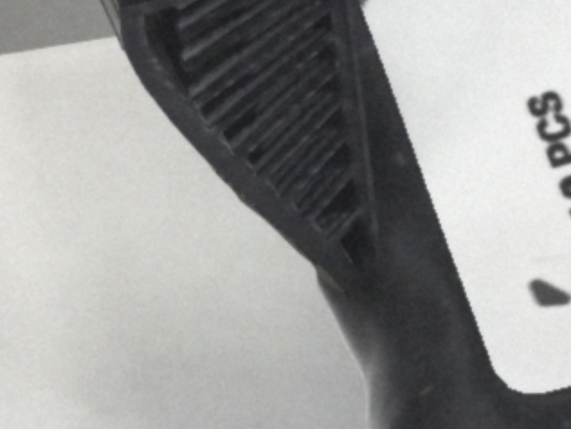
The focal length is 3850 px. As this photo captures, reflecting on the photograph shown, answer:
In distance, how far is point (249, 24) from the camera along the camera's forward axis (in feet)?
1.34

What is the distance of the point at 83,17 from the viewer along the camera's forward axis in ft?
5.27

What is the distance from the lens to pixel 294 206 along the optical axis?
1.382ft

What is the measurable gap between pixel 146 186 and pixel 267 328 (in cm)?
2.9

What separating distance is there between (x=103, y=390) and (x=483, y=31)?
7.4cm

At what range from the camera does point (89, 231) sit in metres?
0.50

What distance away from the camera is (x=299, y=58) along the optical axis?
0.41 meters

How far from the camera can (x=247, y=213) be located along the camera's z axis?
1.637ft

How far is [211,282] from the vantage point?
19.33 inches

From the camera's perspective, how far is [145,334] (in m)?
0.48

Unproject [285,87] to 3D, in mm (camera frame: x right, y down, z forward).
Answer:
(0, -14, 416)

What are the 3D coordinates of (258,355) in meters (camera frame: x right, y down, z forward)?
(-0.003, 0.018, 0.483)

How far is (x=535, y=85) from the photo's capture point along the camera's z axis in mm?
432

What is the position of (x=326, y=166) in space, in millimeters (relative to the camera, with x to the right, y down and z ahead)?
(5, -5, 422)
